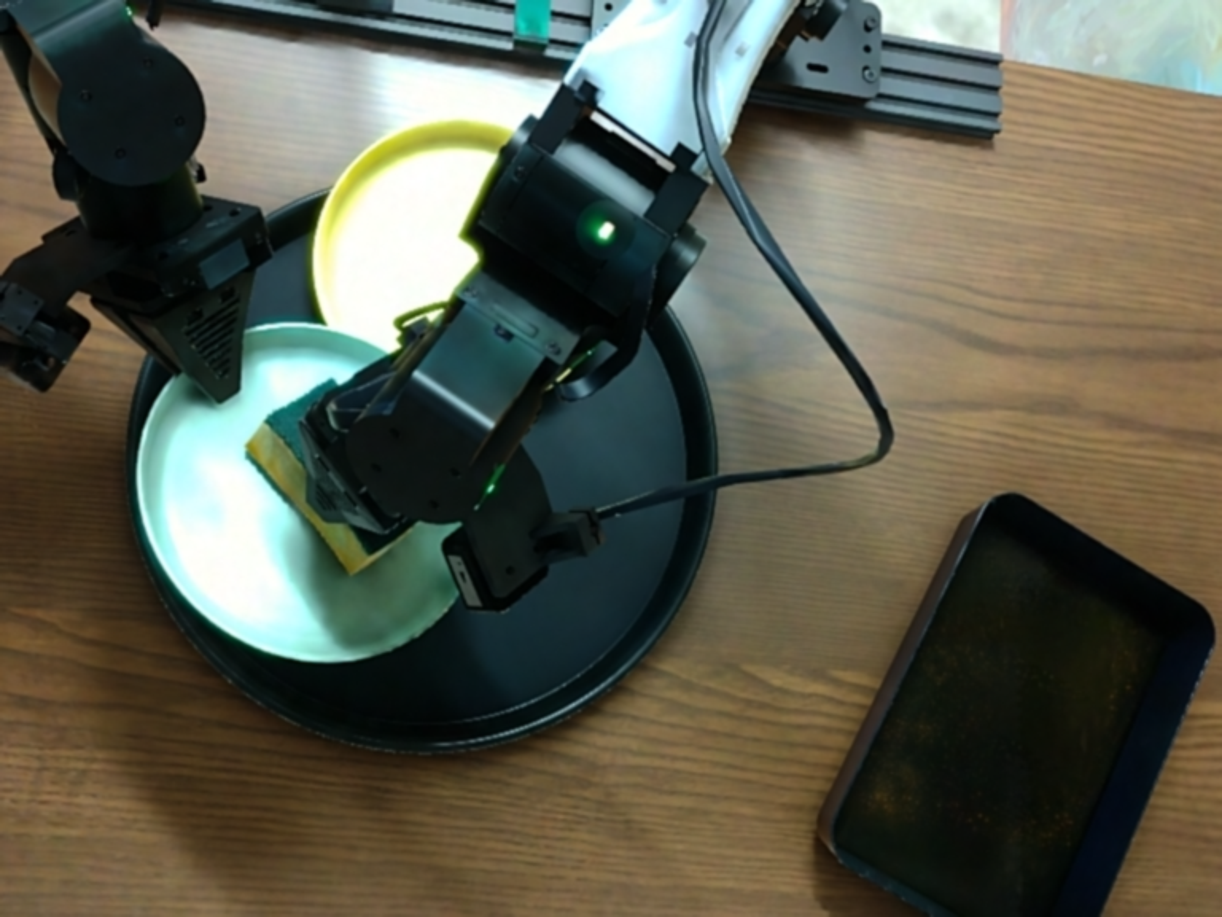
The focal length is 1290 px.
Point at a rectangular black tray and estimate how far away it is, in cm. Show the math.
Position in the image: (1082, 731)
Opposite edges: (891, 663), (1153, 790)
Apparent span = √((1153 − 891)² + (790 − 663)²) = 291 px
Real span ≈ 19.1 cm
Depth = focal length × real span ÷ apparent span = 1290 × 19.1 ÷ 291 = 84.7 cm
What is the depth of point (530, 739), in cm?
80.8
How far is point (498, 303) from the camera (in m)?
0.500
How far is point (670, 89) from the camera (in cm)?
46.5
